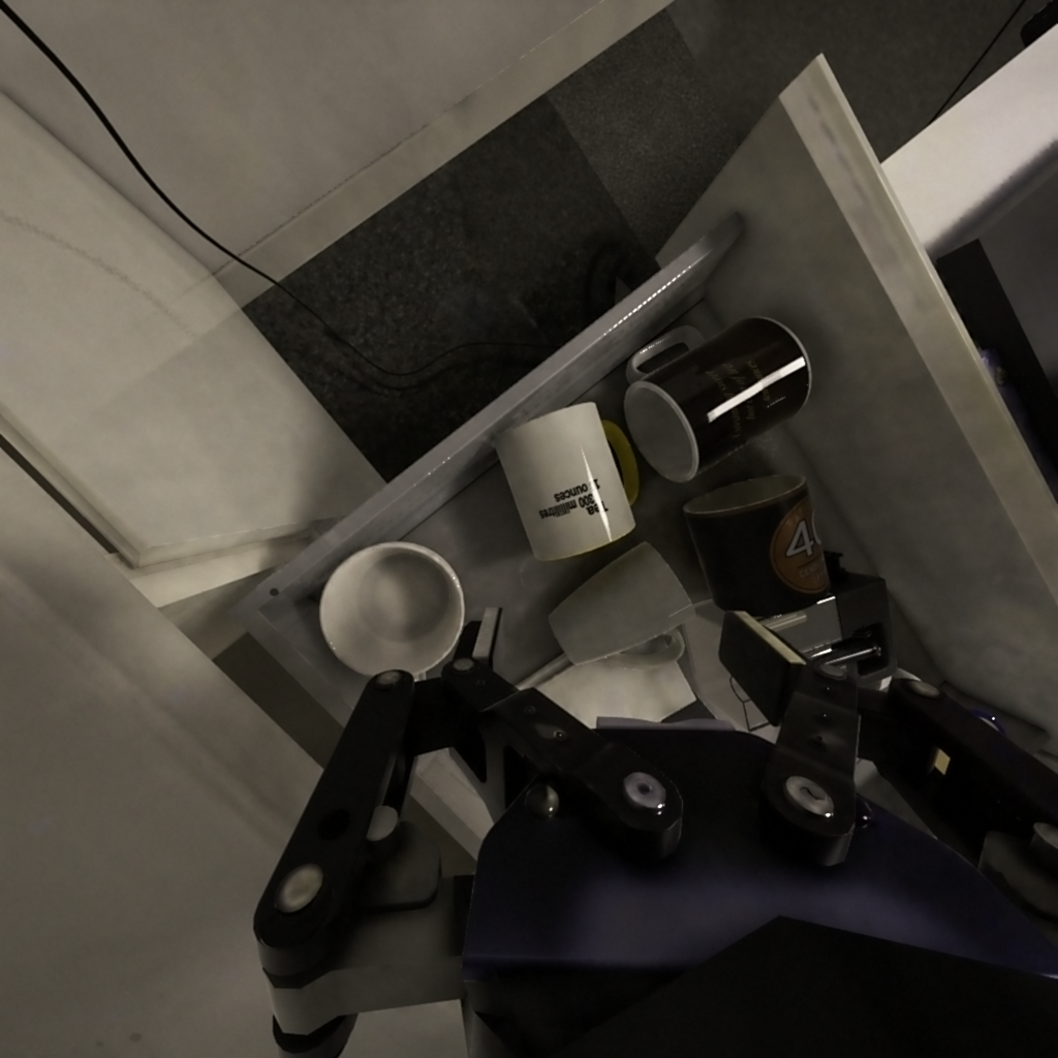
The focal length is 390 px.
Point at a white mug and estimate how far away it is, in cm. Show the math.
Pixel: (565, 490)
Opposite edges: (550, 413), (599, 546)
Span in pixels = sqrt((599 - 550)^2 + (546 - 413)^2) = 142 px
Real span: about 9.5 cm
Distance = focal length * real span / span in pixels = 390 * 9.5 / 142 = 26.1 cm
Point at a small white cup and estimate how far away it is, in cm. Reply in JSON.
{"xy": [384, 585], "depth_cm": 31.9}
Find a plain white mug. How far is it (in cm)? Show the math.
Pixel: (617, 604)
Opposite edges: (570, 660), (681, 586)
Span in pixels = sqrt((681 - 570)^2 + (660 - 586)^2) = 133 px
Real span: about 10.3 cm
Distance = focal length * real span / span in pixels = 390 * 10.3 / 133 = 30.2 cm
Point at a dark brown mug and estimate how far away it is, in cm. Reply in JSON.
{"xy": [690, 395], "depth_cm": 26.3}
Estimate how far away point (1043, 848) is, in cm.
6.3
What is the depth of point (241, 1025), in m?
0.135
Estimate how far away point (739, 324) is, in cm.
28.9
